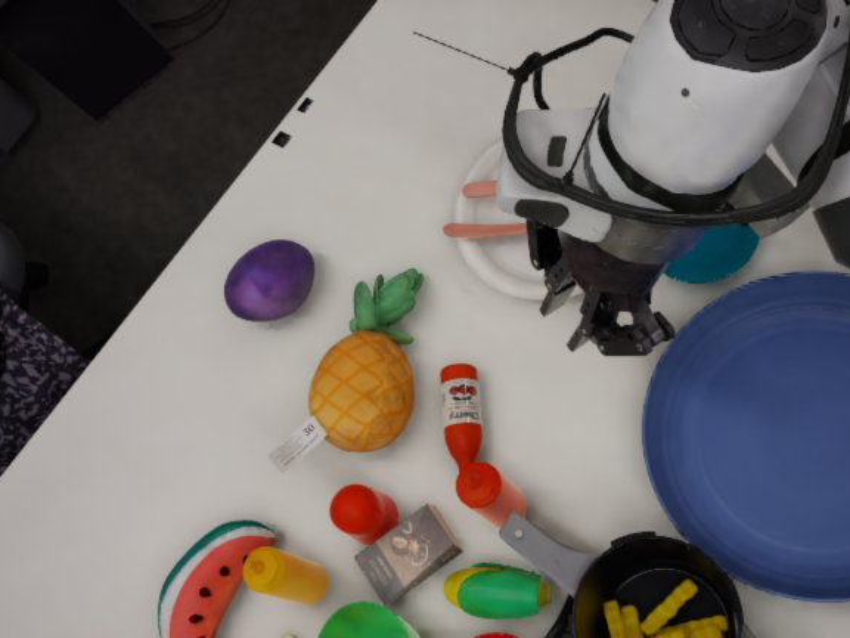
> need distance the pink fork near column 518, row 228 to the small printed box near column 390, row 554
A) 30 centimeters
B) 54 centimeters
A) 30 centimeters
> Who's closer to the camera, the pink fork near column 518, row 228 or the large blue plate near column 769, row 468?
A) the pink fork
B) the large blue plate
B) the large blue plate
> How big is the small printed box near column 390, row 554 along its longest side?
A) 4 centimeters
B) 8 centimeters
C) 16 centimeters
B) 8 centimeters
> The small printed box near column 390, row 554 — how wide is it in reality?
A) 1 centimeter
B) 5 centimeters
C) 2 centimeters
B) 5 centimeters
